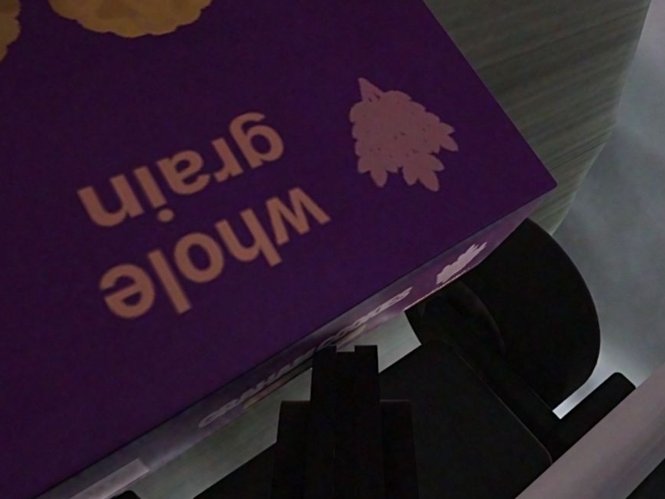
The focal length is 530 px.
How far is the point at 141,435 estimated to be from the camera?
8.5 cm

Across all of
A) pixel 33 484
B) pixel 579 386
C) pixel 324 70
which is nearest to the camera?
pixel 33 484

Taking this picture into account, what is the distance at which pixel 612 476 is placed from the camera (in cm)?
27.5

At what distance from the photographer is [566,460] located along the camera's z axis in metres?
0.295

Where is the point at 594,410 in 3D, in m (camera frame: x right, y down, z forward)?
(0.191, 0.117, 0.379)

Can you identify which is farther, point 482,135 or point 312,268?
point 482,135

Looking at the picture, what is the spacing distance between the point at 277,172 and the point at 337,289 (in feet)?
0.089

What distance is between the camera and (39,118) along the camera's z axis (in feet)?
0.326

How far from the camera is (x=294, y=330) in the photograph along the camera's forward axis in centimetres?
9.7

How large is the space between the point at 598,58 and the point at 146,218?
1.731 feet

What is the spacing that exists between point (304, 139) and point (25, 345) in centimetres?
6.4

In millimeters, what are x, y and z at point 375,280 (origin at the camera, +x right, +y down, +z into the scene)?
(9, 6, 105)

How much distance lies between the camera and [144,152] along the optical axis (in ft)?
0.335

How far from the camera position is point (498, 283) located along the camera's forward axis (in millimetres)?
386

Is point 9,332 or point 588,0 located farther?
point 588,0

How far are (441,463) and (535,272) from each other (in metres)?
0.150

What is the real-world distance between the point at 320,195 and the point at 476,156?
0.134ft

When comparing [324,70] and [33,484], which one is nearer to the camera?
[33,484]

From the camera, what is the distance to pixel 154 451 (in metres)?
0.095

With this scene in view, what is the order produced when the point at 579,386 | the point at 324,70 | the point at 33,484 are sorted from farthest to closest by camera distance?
the point at 579,386 > the point at 324,70 > the point at 33,484

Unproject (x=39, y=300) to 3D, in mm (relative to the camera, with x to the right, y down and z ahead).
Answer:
(-48, 8, 88)

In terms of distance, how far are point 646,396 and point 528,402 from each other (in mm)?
91

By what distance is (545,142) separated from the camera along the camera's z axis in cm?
55.7
